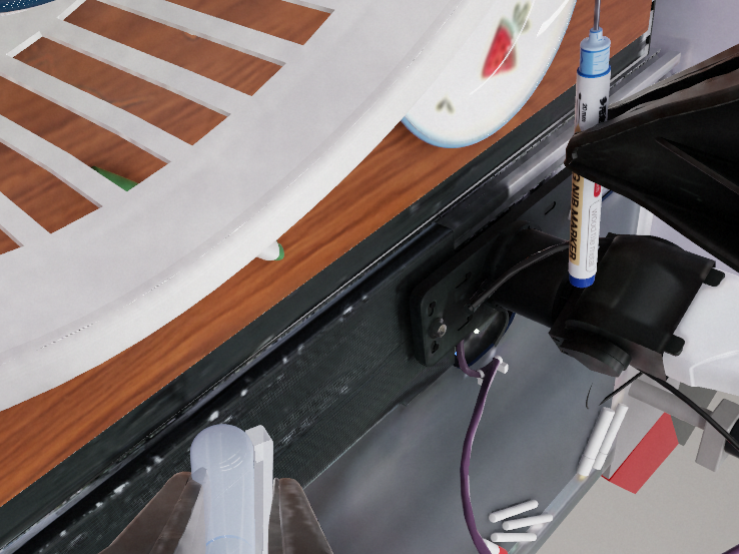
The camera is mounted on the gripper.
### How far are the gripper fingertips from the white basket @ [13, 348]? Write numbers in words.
Forty-nine millimetres

